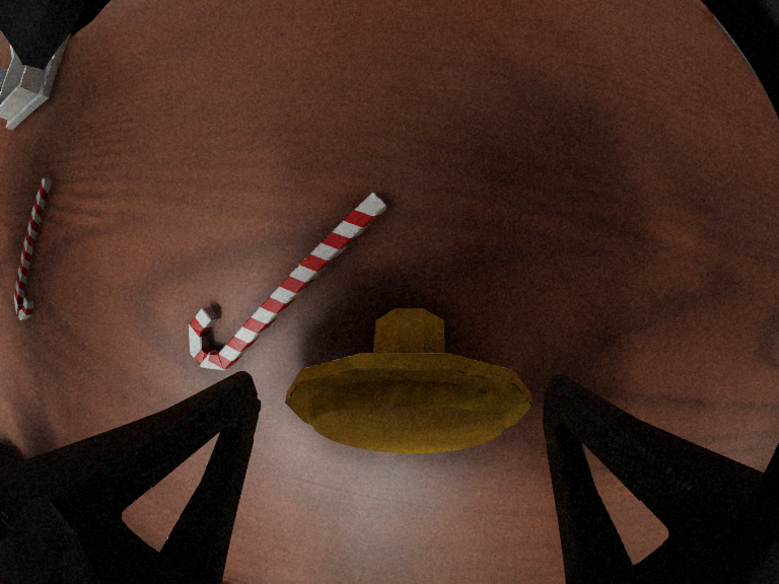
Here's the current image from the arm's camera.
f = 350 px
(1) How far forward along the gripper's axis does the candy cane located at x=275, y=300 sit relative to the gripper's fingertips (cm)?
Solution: Roughly 3.1 cm.
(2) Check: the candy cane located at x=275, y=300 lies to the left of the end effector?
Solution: Yes.
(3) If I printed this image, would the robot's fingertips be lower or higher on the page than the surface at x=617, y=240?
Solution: Lower.
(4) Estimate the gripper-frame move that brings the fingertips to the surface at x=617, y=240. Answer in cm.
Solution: 8.6 cm right / 3.6 cm up / 4.5 cm forward.
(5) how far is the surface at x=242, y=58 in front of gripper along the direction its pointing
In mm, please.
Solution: Roughly 87 mm.
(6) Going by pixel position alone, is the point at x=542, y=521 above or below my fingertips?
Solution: Below.
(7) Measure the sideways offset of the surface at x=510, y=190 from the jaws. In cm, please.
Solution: 4.0 cm right.
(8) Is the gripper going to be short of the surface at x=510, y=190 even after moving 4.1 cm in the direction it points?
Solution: Yes.
